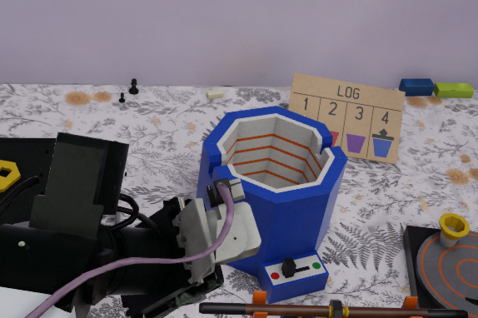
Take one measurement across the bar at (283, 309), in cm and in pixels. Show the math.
True size ≈ 14.8 cm
Edges: (199, 307), (332, 311)
Size in pixels = √((332 − 199)² + (311 − 307)²) = 133 px
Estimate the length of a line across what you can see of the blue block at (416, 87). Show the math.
True size ≈ 6.7 cm
Edges: (398, 87), (433, 87)
Size in pixels = 433 − 398 = 35 px
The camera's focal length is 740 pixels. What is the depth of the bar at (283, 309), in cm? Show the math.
Distance from the camera = focal length × true size / size in pixels = 740 × 14.8 / 133 = 82.3 cm
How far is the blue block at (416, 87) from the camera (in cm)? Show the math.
Distance from the camera = focal length × true size / size in pixels = 740 × 6.7 / 35 = 141.7 cm
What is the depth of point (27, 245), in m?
0.500
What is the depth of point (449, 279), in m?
1.044
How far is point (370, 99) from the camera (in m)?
1.279
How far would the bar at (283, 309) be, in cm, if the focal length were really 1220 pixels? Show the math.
Distance from the camera = focal length × true size / size in pixels = 1220 × 14.8 / 133 = 135.8 cm
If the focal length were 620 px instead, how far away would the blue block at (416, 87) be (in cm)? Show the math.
Distance from the camera = focal length × true size / size in pixels = 620 × 6.7 / 35 = 118.7 cm
